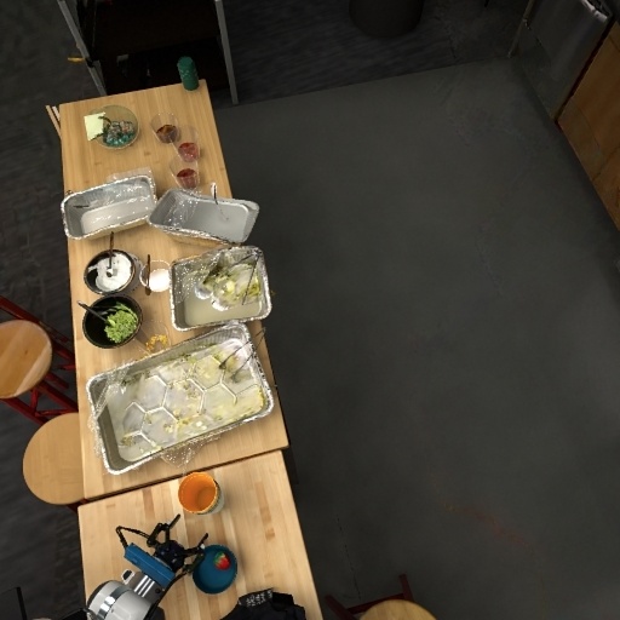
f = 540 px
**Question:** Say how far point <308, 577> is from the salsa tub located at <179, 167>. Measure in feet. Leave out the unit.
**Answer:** 4.7

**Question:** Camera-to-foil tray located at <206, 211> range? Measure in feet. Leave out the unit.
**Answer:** 6.4

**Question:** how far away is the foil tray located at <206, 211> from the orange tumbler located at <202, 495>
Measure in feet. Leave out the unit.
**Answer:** 3.3

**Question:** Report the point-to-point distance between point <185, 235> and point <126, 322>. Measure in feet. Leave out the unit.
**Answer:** 1.1

